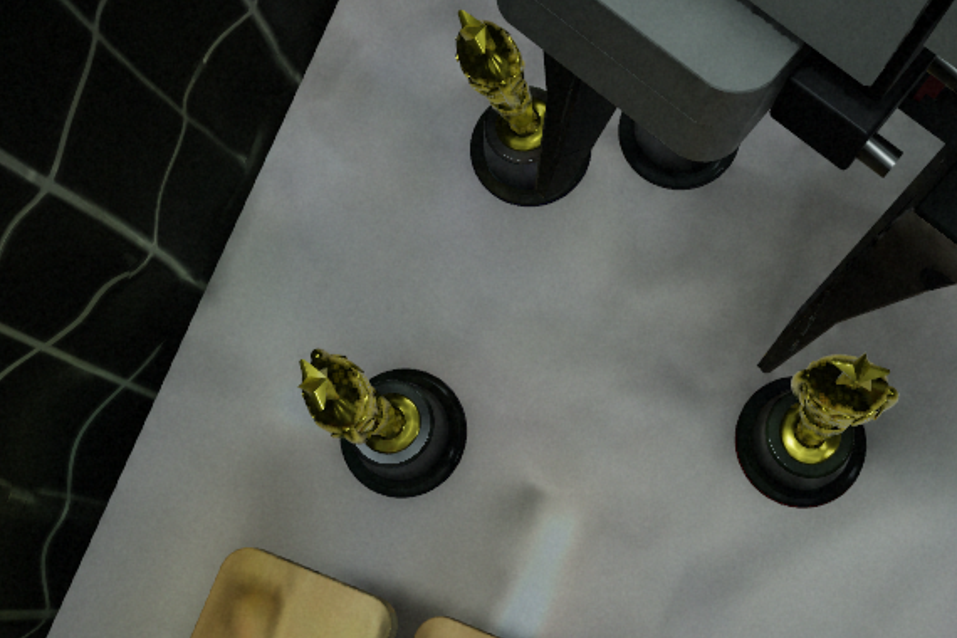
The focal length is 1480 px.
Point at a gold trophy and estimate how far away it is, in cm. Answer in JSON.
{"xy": [831, 398], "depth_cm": 45.2}
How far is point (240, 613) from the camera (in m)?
0.431
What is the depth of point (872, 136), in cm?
18.8
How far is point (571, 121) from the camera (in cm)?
31.9
